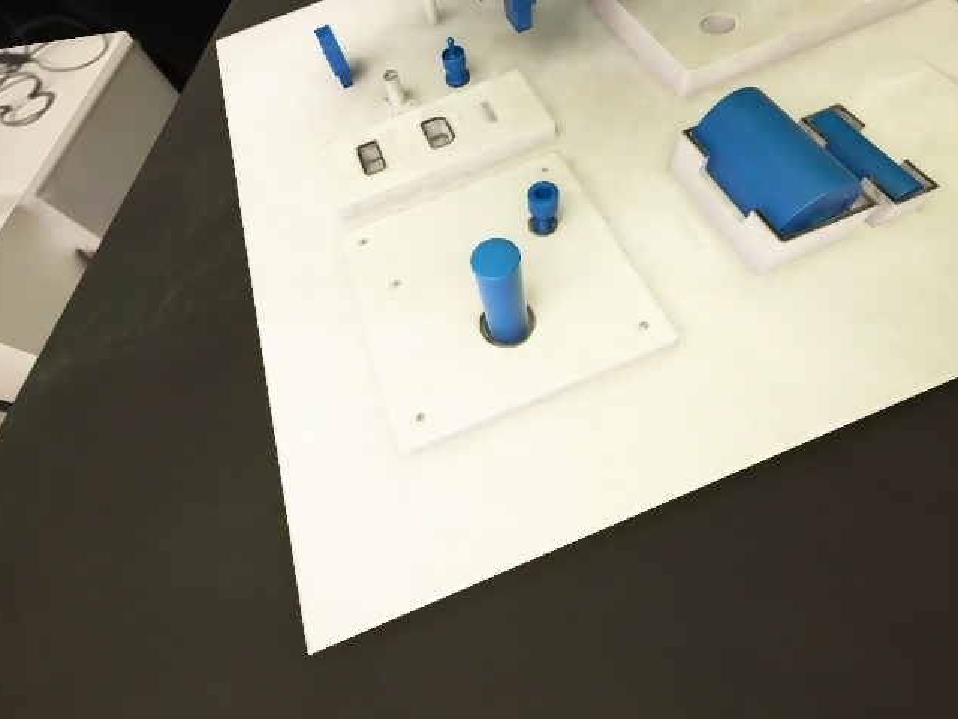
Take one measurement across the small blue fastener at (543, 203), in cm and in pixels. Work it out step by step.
Actual span ~ 2.1 cm
Edges: (543, 181), (543, 233)
Apparent span = 233 - 181 = 52 px
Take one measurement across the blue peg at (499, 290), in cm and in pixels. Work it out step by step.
Actual span ~ 1.5 cm
Edges: (479, 293), (523, 288)
Apparent span = sqrt((523 - 479)**2 + (293 - 288)**2) = 44 px
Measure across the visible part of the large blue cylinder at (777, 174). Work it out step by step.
Actual span ~ 6.2 cm
Edges: (708, 111), (826, 220)
Apparent span = sqrt((826 - 708)**2 + (220 - 111)**2) = 161 px
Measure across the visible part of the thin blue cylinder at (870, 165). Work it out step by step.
Actual span ~ 5.0 cm
Edges: (814, 118), (907, 196)
Apparent span = sqrt((907 - 814)**2 + (196 - 118)**2) = 121 px
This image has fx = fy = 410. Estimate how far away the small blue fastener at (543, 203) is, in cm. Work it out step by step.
Depth = focal length * actual span / apparent span = 410 * 2.1 / 52 = 16.6 cm
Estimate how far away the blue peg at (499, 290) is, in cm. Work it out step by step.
Depth = focal length * actual span / apparent span = 410 * 1.5 / 44 = 14.0 cm
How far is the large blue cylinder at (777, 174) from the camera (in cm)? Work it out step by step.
Depth = focal length * actual span / apparent span = 410 * 6.2 / 161 = 15.8 cm
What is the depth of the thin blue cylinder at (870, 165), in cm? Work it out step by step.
Depth = focal length * actual span / apparent span = 410 * 5.0 / 121 = 16.9 cm
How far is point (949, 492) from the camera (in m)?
0.134
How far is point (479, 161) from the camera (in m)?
0.206
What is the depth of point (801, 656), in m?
0.122
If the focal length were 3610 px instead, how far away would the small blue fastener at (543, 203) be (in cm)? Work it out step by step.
Depth = focal length * actual span / apparent span = 3610 * 2.1 / 52 = 145.8 cm
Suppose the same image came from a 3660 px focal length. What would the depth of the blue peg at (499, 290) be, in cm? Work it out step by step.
Depth = focal length * actual span / apparent span = 3660 * 1.5 / 44 = 124.8 cm
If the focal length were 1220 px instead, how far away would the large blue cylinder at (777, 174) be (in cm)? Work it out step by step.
Depth = focal length * actual span / apparent span = 1220 * 6.2 / 161 = 47.0 cm
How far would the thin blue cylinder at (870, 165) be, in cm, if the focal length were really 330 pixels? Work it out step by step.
Depth = focal length * actual span / apparent span = 330 * 5.0 / 121 = 13.6 cm
